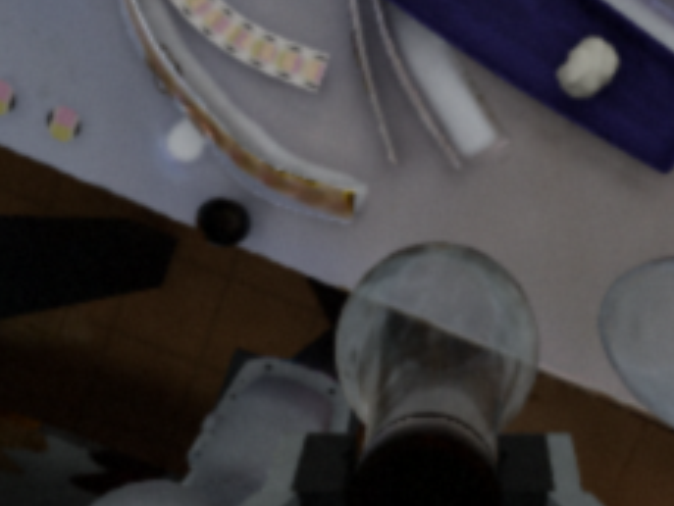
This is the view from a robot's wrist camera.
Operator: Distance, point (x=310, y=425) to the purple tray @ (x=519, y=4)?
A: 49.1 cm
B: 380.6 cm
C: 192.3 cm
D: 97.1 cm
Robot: A
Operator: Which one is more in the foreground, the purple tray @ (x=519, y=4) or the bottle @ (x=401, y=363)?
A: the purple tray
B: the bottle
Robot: B
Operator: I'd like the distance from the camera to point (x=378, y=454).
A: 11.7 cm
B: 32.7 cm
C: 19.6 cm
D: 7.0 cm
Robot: A
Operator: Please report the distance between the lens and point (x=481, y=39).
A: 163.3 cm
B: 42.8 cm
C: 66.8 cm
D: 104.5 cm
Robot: B
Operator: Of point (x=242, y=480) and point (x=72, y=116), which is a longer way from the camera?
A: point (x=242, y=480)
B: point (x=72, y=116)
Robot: A
